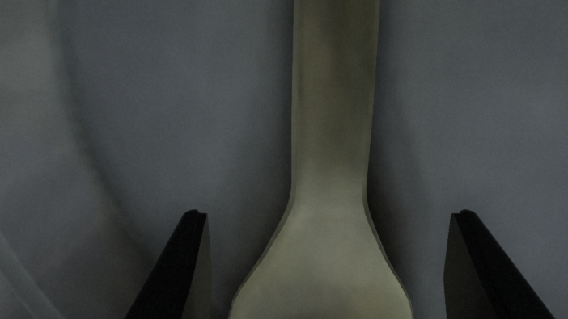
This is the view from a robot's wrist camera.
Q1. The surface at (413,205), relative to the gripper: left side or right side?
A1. right

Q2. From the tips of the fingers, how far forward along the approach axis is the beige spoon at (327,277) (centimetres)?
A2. roughly 2.2 centimetres

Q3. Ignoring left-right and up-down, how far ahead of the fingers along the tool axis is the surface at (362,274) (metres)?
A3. roughly 0.020 metres

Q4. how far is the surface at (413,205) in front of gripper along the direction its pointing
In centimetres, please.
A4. roughly 2.6 centimetres

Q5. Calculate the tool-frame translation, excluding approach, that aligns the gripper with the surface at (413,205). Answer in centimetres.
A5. 1.7 centimetres right, then 1.1 centimetres down

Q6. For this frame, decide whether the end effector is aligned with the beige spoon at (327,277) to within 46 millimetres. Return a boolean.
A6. true

